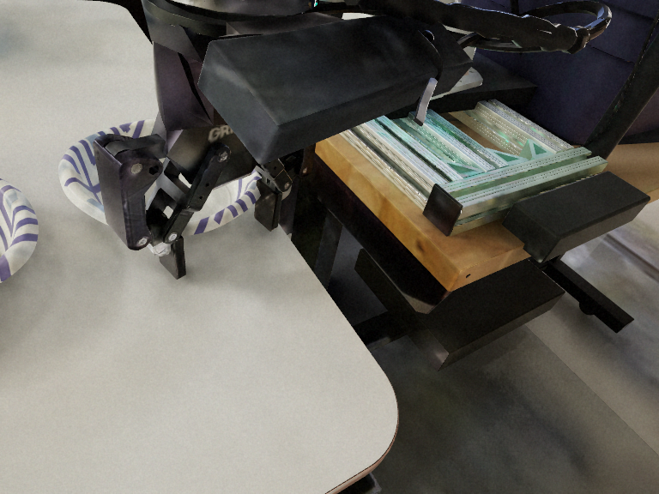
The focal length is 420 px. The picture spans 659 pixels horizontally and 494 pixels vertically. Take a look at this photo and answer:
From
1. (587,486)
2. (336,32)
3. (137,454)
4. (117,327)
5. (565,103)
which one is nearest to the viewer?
(336,32)

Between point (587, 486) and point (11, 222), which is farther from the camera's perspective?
point (587, 486)

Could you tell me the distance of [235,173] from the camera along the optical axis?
10.43 inches

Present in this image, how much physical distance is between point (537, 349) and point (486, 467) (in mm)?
451

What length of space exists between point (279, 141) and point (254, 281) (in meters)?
0.183

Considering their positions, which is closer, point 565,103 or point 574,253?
point 565,103

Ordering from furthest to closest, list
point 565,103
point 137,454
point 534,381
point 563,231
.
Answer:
1. point 534,381
2. point 565,103
3. point 563,231
4. point 137,454

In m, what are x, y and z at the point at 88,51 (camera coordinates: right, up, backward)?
(-0.299, 0.244, -0.522)

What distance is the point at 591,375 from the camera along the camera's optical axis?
4.142 ft

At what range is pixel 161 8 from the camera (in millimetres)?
177

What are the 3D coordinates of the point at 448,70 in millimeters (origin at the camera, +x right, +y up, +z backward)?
(55, 82, -194)

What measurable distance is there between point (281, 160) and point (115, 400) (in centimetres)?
18.8

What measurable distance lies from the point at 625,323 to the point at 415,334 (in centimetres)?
73.8

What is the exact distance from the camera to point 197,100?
20.0 centimetres

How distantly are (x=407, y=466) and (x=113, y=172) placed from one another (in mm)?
978

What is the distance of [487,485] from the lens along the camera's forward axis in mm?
971

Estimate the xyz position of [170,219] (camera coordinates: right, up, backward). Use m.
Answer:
(-0.094, 0.016, -0.247)

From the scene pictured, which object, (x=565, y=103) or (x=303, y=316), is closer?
(x=303, y=316)

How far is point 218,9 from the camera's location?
0.166 meters

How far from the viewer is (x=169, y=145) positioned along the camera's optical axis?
21.9 centimetres

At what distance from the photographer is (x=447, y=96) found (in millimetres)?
537

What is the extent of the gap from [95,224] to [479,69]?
1.889 ft

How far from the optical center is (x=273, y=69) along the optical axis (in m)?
0.137
